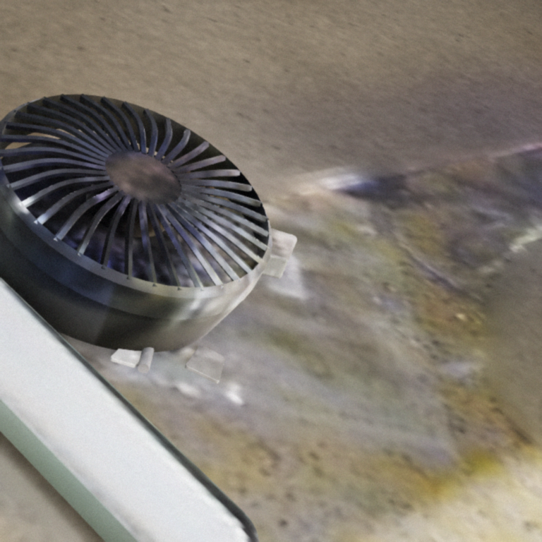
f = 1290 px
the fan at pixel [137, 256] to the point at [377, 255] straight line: 0.295 m.
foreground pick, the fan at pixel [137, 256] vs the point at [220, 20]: The fan at pixel [137, 256].
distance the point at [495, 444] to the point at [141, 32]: 0.607 m.
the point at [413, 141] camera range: 1.321 m.
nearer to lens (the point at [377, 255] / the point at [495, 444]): The point at [495, 444].
